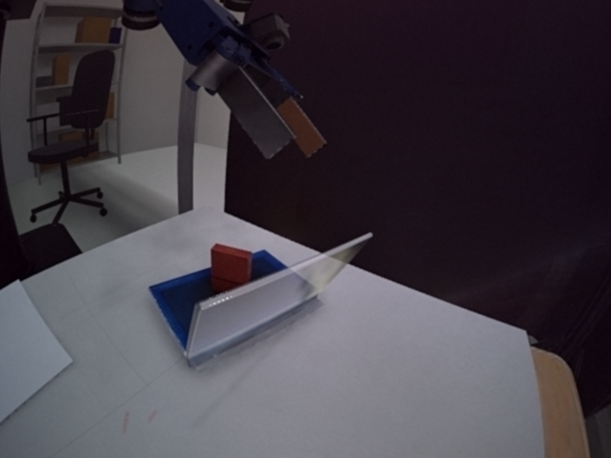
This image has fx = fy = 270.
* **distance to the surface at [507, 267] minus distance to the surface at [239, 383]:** 735 mm
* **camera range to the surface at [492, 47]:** 654 mm
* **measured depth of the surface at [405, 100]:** 934 mm
